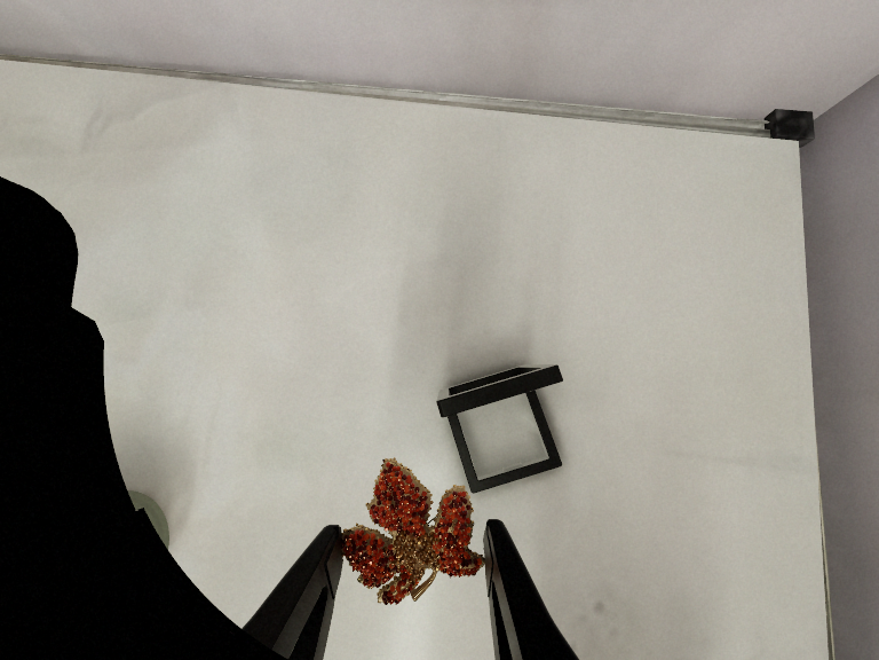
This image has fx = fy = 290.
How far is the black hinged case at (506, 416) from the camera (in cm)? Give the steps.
Actual span ≈ 7.9 cm
Endpoints: (494, 373), (525, 477)
Apparent span = √((525 - 494)² + (477 - 373)²) = 109 px
Distance = focal length × actual span / apparent span = 290 × 7.9 / 109 = 21.0 cm
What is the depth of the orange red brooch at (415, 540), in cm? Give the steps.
Actual span ≈ 3.9 cm
Endpoints: (369, 515), (475, 574)
Apparent span = √((475 - 369)² + (574 - 515)²) = 121 px
Distance = focal length × actual span / apparent span = 290 × 3.9 / 121 = 9.3 cm
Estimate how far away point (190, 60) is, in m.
0.312
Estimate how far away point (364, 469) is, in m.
0.228
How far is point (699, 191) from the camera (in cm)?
25.9
